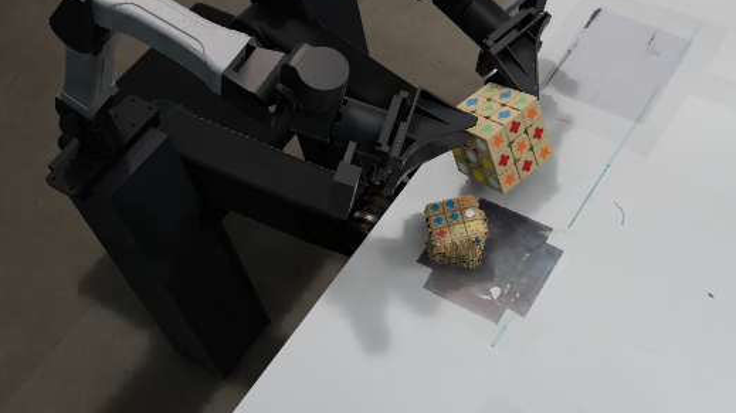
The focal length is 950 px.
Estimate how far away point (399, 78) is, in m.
1.66
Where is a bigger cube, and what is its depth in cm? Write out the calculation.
Location: (501, 139)
Opposite edges: (467, 98), (529, 174)
Size in pixels = √((529 - 467)² + (174 - 98)²) = 98 px
Physical size ≈ 12.4 cm
Distance = focal length × physical size / size in pixels = 950 × 12.4 / 98 = 120.2 cm
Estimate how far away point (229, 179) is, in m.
1.56
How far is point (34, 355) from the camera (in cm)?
204.8
